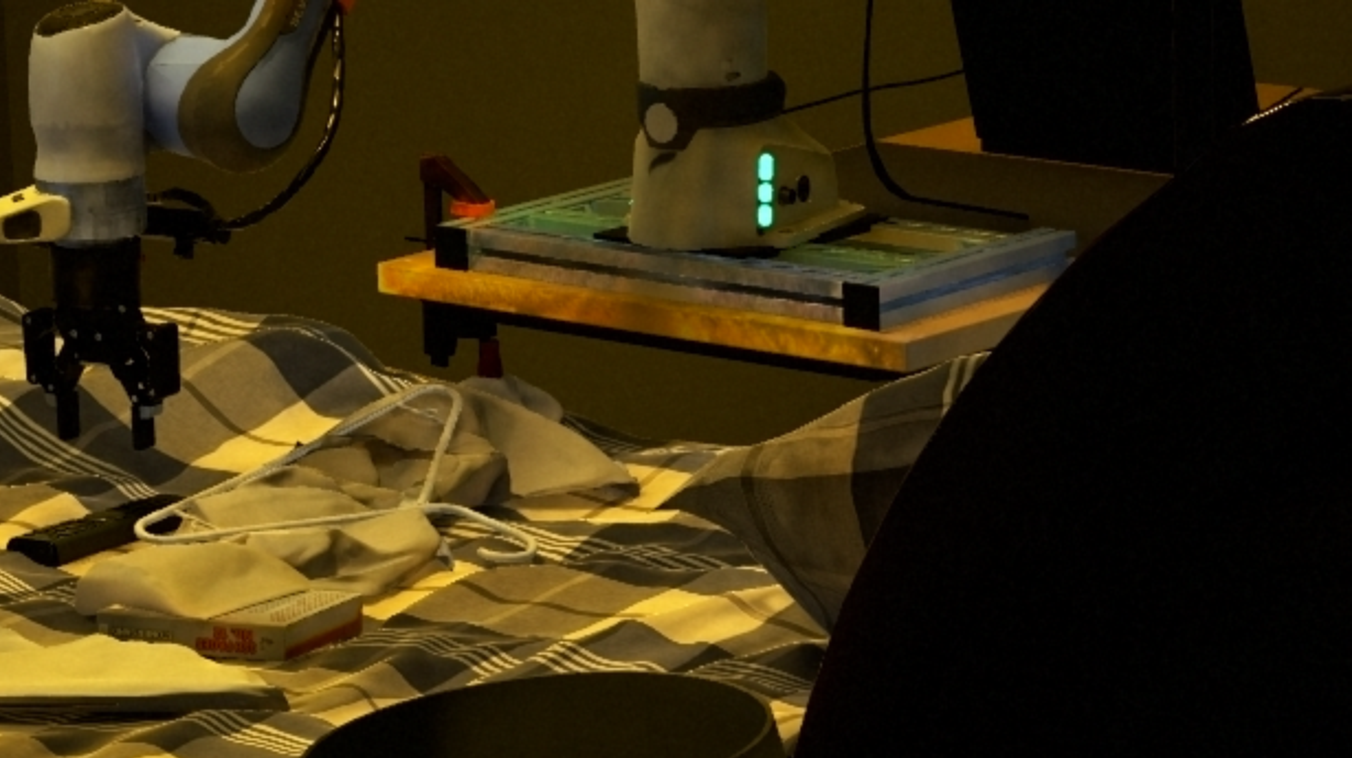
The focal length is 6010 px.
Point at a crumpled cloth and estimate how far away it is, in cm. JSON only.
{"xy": [216, 578], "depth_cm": 455.9}
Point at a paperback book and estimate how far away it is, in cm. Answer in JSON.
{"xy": [302, 618], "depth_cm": 446.1}
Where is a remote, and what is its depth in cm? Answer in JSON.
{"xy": [86, 530], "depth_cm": 478.1}
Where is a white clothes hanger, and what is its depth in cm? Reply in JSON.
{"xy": [196, 537], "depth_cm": 464.3}
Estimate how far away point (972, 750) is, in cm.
298.1
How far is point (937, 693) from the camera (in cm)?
298.6
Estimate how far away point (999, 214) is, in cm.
539.7
